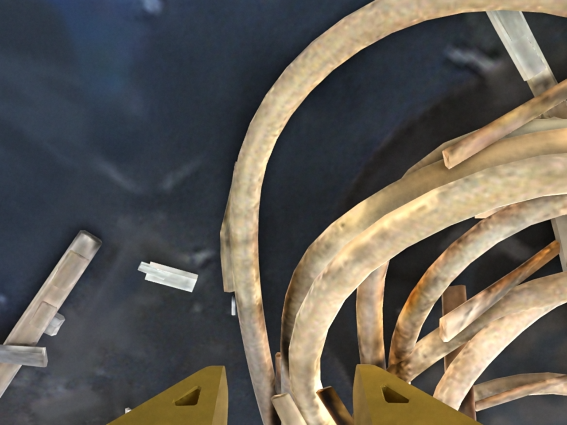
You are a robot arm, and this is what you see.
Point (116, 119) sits 142 millimetres from the camera.
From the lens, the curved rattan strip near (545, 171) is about 90 millimetres away.
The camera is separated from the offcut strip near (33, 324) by 172 millimetres.
